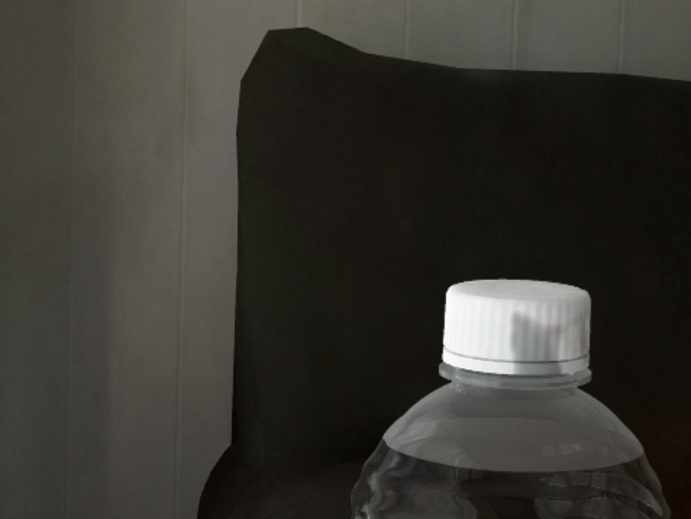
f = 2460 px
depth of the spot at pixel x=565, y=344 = 0.467m.
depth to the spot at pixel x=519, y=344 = 0.464m.
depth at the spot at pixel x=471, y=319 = 0.467m.
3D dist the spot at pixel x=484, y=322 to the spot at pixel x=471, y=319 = 0.003m.
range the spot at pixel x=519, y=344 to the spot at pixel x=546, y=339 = 0.005m.
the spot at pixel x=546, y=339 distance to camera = 0.465m.
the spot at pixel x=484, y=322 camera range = 0.465m.
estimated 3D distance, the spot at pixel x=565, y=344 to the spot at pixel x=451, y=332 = 0.022m.
